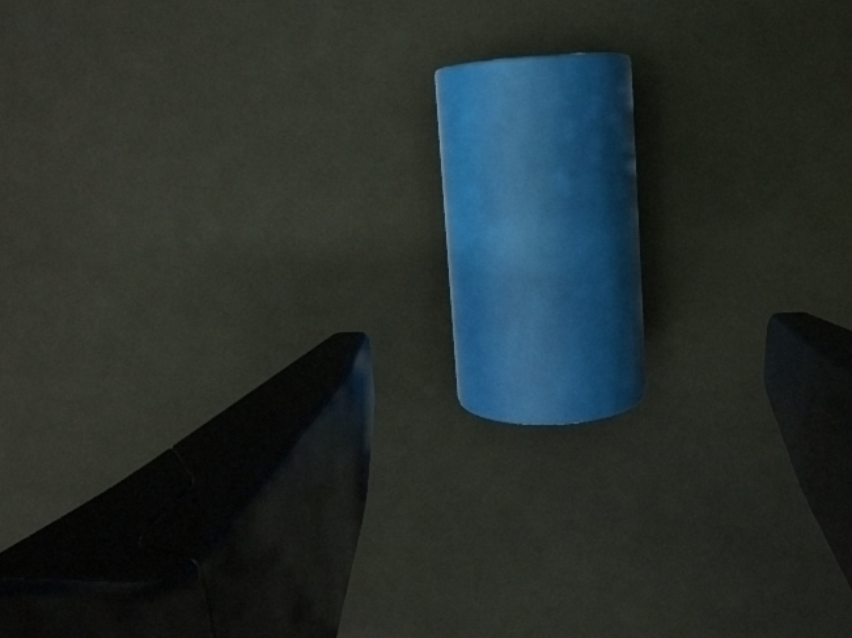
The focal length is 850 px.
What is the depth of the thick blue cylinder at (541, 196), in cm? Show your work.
Physical size: about 5.7 cm
Opposite edges: (531, 56), (558, 424)
Size in the image = sqrt((558 - 531)^2 + (424 - 56)^2) = 369 px
Depth = focal length * physical size / size in the image = 850 * 5.7 / 369 = 13.1 cm
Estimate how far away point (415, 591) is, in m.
0.173
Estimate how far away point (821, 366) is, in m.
0.090
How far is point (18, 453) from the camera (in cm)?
17.1
